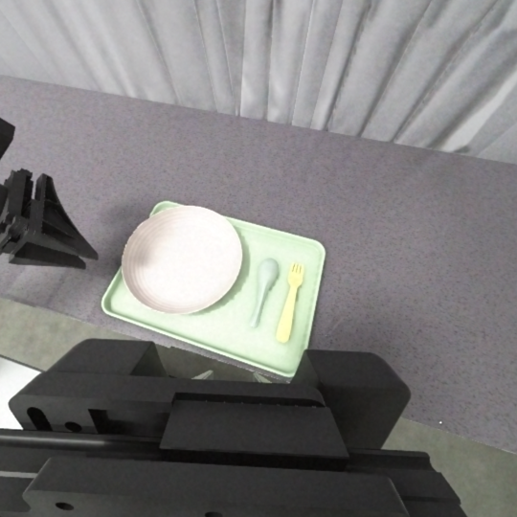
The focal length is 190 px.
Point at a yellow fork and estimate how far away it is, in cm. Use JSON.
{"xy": [286, 321], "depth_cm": 33.5}
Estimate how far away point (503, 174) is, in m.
0.46
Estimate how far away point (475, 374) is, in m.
0.32
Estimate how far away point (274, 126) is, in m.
0.52
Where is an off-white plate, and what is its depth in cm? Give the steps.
Pixel: (170, 259)
Opposite edges: (139, 302), (223, 218)
Apparent size = sqrt((223 - 139)^2 + (302 - 218)^2) = 119 px
Actual size: about 22.3 cm
Distance from the camera = focal length * actual size / apparent size = 190 * 22.3 / 119 = 35.6 cm
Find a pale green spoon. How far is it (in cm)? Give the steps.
Pixel: (266, 277)
Opposite edges: (254, 327), (271, 257)
Apparent size = sqrt((271 - 254)^2 + (327 - 257)^2) = 72 px
Actual size: about 13.7 cm
Distance from the camera = focal length * actual size / apparent size = 190 * 13.7 / 72 = 36.2 cm
